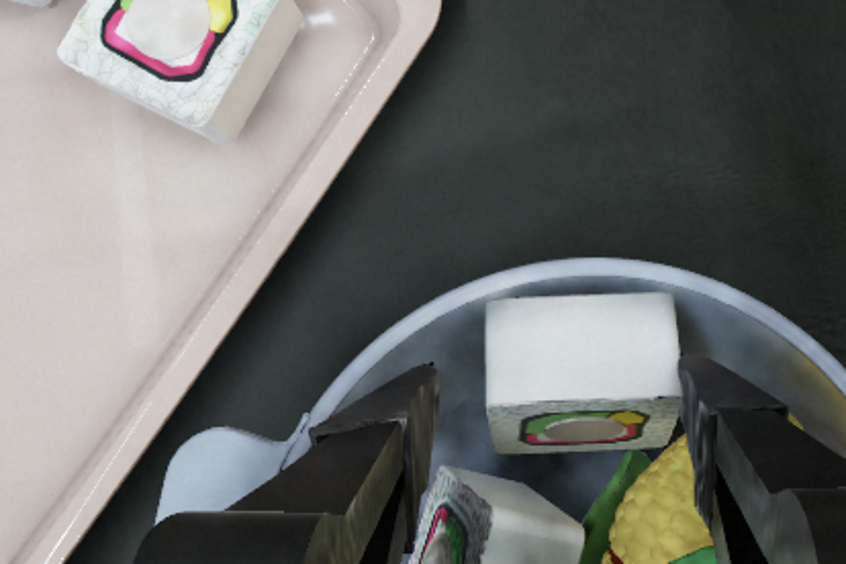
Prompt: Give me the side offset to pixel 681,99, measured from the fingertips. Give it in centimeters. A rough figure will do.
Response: right 3

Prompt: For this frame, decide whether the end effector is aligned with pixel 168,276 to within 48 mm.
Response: Nope.

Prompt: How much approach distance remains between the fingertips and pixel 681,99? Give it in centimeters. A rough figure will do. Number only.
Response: 6

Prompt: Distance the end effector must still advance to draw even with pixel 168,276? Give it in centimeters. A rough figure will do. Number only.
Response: 4

